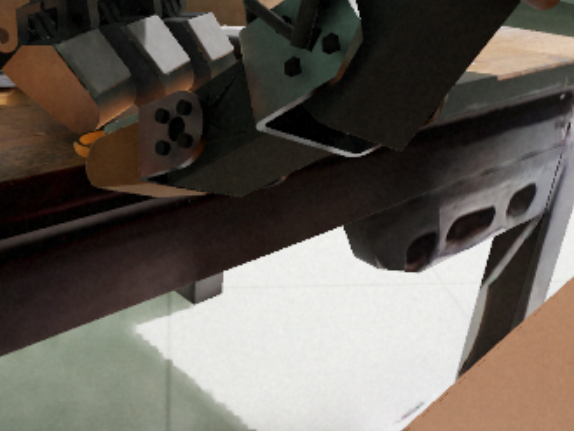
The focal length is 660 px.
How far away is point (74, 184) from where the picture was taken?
205mm

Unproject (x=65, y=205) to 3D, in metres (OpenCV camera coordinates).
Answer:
(-0.070, -0.003, 0.206)

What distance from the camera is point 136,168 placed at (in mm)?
183

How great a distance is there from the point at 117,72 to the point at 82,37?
0.017 metres

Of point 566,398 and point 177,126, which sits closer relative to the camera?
point 177,126

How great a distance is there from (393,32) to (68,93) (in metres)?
0.132

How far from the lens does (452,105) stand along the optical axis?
348mm

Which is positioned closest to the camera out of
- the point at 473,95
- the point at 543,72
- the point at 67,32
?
the point at 67,32

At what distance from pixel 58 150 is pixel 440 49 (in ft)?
0.430

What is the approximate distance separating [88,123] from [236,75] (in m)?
0.086

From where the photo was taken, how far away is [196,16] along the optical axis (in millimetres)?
288

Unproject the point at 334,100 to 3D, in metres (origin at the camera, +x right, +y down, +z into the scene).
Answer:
(0.010, -0.024, 0.136)

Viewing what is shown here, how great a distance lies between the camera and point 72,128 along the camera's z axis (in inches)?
8.94

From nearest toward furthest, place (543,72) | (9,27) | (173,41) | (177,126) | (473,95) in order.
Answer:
1. (177,126)
2. (9,27)
3. (173,41)
4. (473,95)
5. (543,72)

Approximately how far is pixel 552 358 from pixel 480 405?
0.178ft

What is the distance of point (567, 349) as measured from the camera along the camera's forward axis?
306 millimetres

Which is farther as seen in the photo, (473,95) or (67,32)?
(473,95)

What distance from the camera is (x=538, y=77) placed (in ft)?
1.337

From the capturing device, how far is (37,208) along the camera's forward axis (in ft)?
0.654

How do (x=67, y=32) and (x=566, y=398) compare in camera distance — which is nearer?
(x=67, y=32)

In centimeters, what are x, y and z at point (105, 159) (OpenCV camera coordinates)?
(-5.4, -1.7, 19.3)

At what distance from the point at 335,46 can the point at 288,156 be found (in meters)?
0.044

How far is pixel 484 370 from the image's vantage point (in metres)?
0.287
